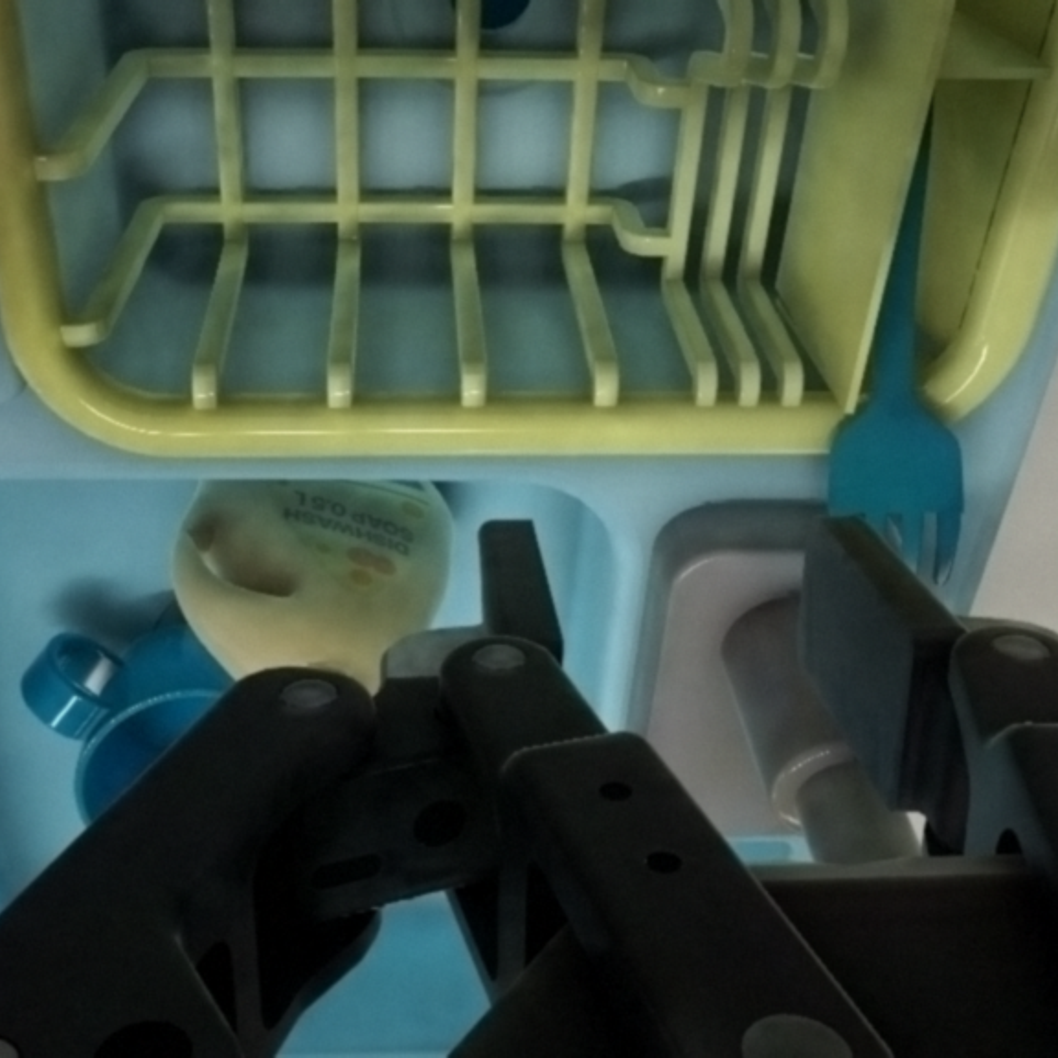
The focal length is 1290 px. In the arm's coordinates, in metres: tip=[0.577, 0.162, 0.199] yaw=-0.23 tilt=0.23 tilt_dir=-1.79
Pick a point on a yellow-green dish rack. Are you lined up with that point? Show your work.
Yellow-green dish rack: pixel (1005, 215)
Spot straight below the gripper: (558, 212)
Gap right in the picture ≈ 0.071 m
Gap up in the picture ≈ 0.019 m
Picture right, in the arm's axes = (cos(yaw), sin(yaw)) = (cos(-0.23), sin(-0.23)) = (0.974, -0.228)
Picture up, in the arm's axes = (-sin(yaw), cos(yaw)) = (0.228, 0.974)
Move = gap right × picture right + gap up × picture up = 0.071 × (0.974, -0.228) + 0.019 × (0.228, 0.974) = (0.073, 0.002) m
Goal = tip + move = (0.577, 0.162) + (0.073, 0.002) = (0.650, 0.164) m
Distance to move = √(0.073² + 0.002²) = 0.073 m
Lined up (within 0.02 m)? 0.073 ≥ 0.02, so no
